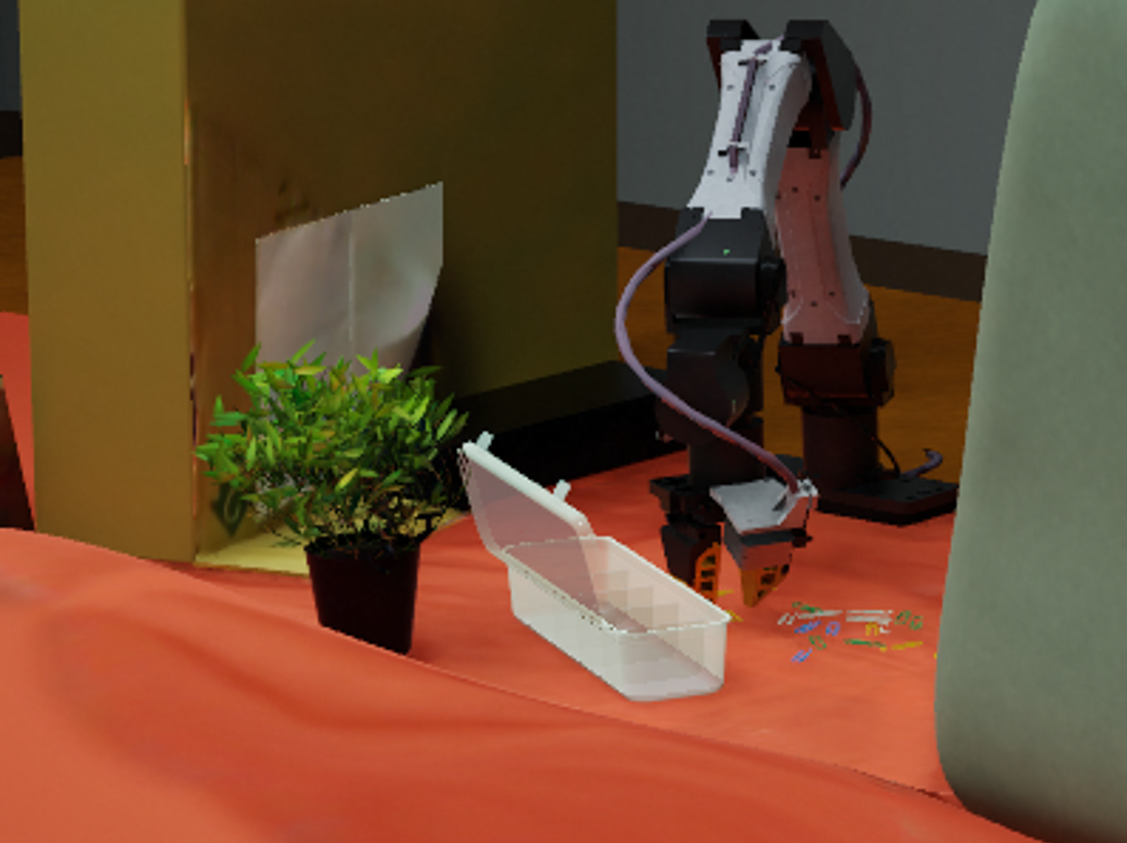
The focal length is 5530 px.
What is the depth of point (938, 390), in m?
4.91
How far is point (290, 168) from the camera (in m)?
4.40
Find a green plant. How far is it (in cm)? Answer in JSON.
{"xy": [381, 577], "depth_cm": 403.1}
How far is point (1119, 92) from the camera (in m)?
3.34
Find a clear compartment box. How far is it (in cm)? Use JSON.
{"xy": [651, 634], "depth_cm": 390.2}
